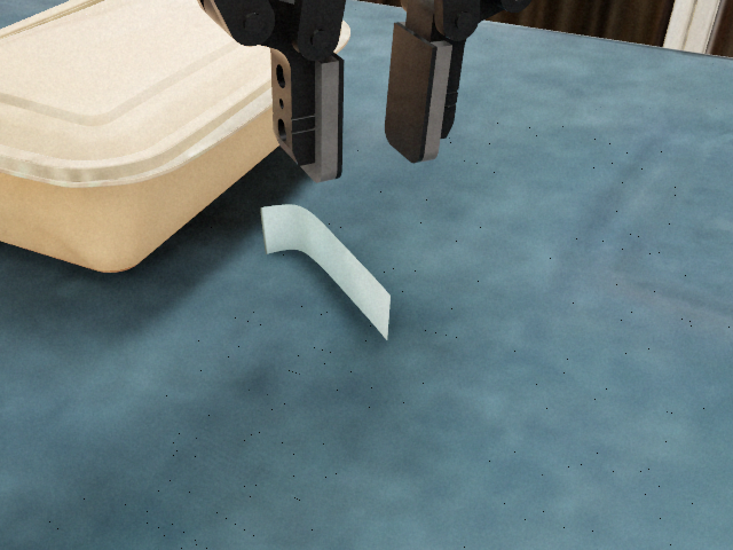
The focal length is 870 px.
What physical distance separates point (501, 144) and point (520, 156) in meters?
0.014

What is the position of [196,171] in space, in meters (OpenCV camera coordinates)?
(-0.061, -0.037, 0.310)

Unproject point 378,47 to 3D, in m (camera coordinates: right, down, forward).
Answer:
(0.007, -0.134, 0.515)

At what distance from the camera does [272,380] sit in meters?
0.266

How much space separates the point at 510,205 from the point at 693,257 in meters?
0.075

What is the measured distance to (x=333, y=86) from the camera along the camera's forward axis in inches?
9.18

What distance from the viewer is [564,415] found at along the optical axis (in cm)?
26.0

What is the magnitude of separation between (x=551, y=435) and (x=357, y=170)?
0.170 metres

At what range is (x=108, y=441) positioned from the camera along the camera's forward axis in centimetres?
24.1

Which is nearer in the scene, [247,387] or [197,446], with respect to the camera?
[197,446]

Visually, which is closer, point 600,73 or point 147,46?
point 147,46

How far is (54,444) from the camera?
0.239 m

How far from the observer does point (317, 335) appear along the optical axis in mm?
285

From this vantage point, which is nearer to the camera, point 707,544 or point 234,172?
point 707,544

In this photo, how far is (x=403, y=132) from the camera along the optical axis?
26.5 centimetres

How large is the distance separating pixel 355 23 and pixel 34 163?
0.330 meters

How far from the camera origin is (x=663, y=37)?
2.879 ft
